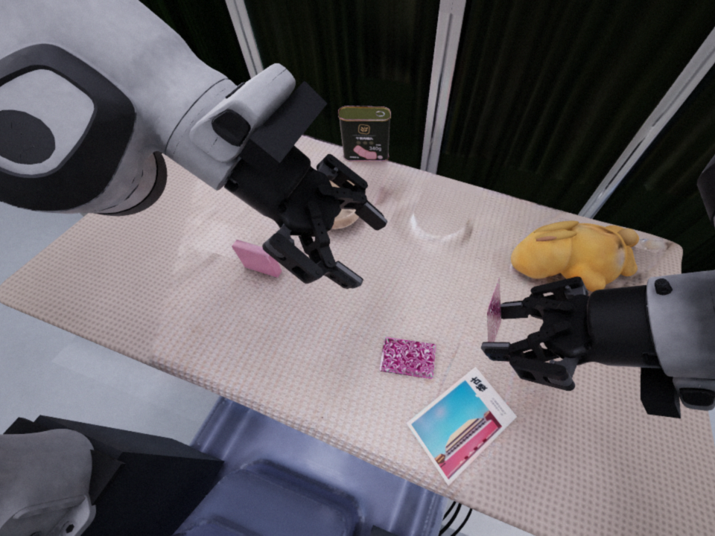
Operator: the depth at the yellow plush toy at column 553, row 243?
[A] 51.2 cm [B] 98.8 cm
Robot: [A] 51.2 cm
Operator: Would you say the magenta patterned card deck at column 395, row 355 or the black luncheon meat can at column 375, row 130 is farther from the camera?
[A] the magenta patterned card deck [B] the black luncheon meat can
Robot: [B] the black luncheon meat can
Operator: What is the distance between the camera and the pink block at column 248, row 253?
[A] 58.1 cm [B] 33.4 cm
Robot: [A] 58.1 cm
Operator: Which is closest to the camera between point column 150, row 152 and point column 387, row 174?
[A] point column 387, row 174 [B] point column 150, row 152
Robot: [B] point column 150, row 152
